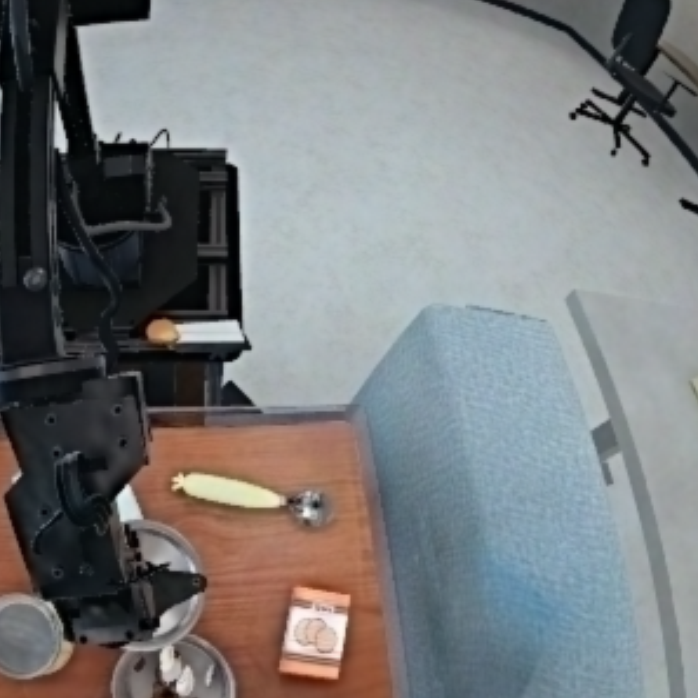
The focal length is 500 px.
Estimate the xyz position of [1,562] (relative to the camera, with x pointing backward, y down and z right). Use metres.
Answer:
(-0.326, 0.176, -0.298)

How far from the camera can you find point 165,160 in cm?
59.3

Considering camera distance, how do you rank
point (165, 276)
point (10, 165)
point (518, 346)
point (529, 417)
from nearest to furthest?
point (10, 165) < point (529, 417) < point (518, 346) < point (165, 276)

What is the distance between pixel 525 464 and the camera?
16.37 inches

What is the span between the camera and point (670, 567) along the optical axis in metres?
0.469

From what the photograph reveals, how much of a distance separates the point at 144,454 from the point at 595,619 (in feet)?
1.234

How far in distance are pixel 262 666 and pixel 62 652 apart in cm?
16.4

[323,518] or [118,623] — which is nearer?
[118,623]

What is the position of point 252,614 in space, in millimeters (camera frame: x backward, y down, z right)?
(-368, 220, -77)

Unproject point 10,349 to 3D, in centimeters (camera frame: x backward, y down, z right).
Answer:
(-15.1, -0.4, -12.0)

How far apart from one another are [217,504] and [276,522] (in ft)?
0.180

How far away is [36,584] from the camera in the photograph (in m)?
0.143

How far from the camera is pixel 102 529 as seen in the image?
0.494 feet

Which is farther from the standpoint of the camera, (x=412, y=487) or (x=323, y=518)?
(x=412, y=487)

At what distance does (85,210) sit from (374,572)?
0.432m

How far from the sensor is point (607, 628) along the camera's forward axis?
0.329 metres

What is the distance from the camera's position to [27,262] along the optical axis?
15.4 centimetres

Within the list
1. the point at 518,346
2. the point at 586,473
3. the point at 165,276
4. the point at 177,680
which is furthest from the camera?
the point at 165,276

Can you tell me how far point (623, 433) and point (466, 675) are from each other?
358 millimetres

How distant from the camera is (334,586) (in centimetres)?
39.9

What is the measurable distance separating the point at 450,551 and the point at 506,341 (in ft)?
0.680

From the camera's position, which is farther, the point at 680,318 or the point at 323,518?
the point at 680,318

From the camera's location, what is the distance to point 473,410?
0.454 metres
